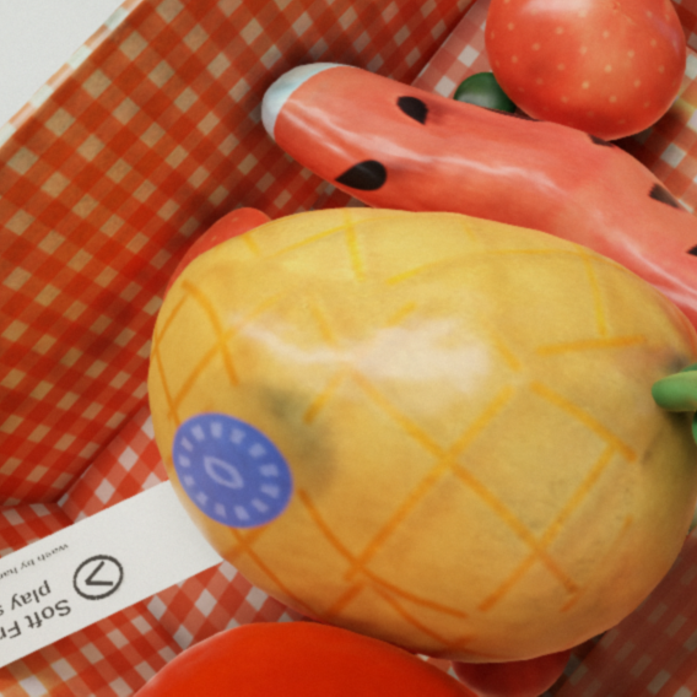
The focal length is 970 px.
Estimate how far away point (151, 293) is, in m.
0.245
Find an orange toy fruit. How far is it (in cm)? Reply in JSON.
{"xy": [426, 414], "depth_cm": 13.9}
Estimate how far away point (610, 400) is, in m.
0.140
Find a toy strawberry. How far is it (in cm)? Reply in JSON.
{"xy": [561, 5], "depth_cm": 21.7}
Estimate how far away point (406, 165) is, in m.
0.209
